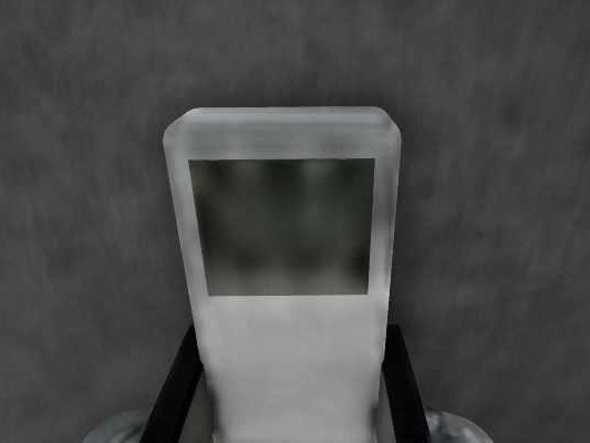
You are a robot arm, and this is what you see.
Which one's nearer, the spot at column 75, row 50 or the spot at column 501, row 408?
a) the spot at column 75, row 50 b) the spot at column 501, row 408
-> a) the spot at column 75, row 50
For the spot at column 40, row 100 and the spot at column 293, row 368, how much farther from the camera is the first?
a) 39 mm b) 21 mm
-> b) 21 mm
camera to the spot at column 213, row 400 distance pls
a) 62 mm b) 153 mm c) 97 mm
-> c) 97 mm
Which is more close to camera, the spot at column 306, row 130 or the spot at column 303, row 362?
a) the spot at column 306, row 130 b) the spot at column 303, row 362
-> a) the spot at column 306, row 130
